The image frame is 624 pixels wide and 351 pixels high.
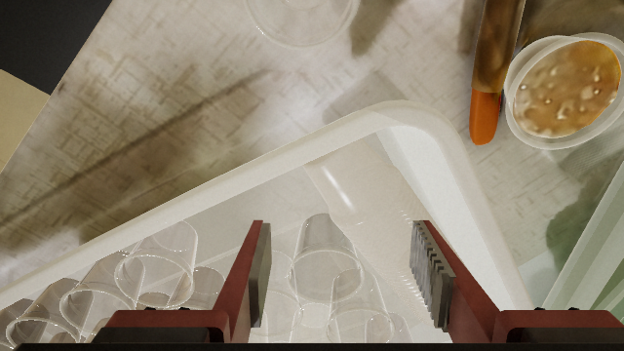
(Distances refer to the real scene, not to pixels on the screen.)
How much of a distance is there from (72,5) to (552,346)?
778 mm

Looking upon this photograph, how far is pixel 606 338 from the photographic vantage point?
0.285 feet

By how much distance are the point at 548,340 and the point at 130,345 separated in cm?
8.4

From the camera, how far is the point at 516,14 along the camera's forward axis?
0.602 feet

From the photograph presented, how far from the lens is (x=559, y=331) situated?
89 mm

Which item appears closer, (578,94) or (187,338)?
(187,338)

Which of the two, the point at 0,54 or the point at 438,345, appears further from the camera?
the point at 0,54

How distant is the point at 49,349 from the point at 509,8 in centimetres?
20.0

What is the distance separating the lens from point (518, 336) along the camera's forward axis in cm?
9.1

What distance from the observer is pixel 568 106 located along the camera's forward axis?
199 millimetres

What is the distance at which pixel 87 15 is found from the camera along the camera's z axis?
669mm

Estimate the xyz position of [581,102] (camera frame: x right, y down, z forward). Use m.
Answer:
(0.127, -0.034, 0.198)

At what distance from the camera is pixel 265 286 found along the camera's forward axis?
0.15 m

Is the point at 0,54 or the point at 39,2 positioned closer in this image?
the point at 39,2

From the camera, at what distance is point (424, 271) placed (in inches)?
5.75

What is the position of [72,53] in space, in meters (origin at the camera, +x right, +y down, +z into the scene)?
(-0.401, -0.205, 0.703)
